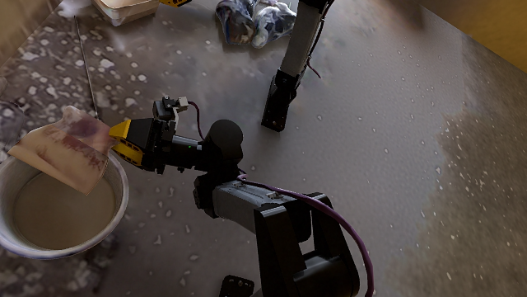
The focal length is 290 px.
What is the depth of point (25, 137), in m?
0.443
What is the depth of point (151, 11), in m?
0.866
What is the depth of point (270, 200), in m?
0.360
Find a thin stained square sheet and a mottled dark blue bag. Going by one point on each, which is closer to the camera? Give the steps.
Thin stained square sheet: at (76, 156), depth: about 45.9 cm
Mottled dark blue bag: at (274, 26), depth: about 98.3 cm
Comparison: 45.9 < 98.3
Answer: thin stained square sheet
